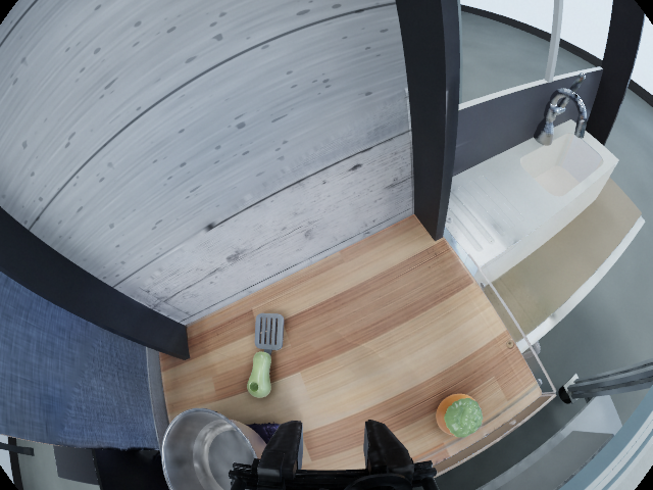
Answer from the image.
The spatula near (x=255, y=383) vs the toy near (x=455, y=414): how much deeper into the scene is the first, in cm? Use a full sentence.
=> The additional distance from the camera to the spatula near (x=255, y=383), beyond the toy near (x=455, y=414), is 8.3 cm.
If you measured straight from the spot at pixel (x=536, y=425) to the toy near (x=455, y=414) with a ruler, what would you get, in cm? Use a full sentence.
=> The distance separating the spot at pixel (x=536, y=425) and the toy near (x=455, y=414) is roughly 67.7 cm.
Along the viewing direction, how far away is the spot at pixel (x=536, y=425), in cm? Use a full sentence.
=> Relative to the camera, the spot at pixel (x=536, y=425) sits at a depth of 46.6 cm.
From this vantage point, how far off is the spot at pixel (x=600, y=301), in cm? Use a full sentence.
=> From the viewpoint of this photo, the spot at pixel (x=600, y=301) is 55.1 cm away.
